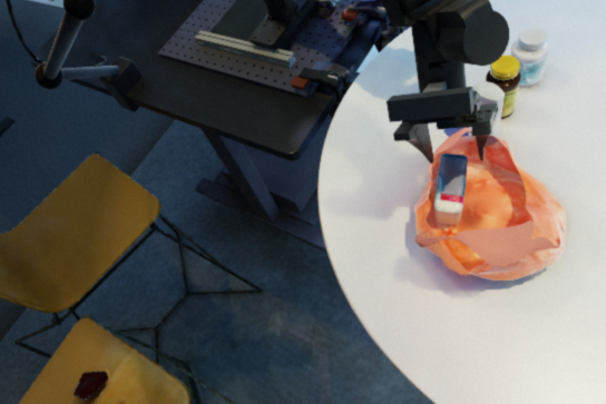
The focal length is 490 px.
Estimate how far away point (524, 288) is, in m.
0.672
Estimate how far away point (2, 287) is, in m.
1.216
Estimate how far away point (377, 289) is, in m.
0.728
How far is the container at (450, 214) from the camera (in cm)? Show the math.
True size ≈ 10.4 cm
Edge pixels: (446, 223), (454, 154)
Size in pixels = √((454 - 446)² + (223 - 154)²) = 69 px
Distance = focal length · true size / size in pixels = 490 · 10.4 / 69 = 73.9 cm
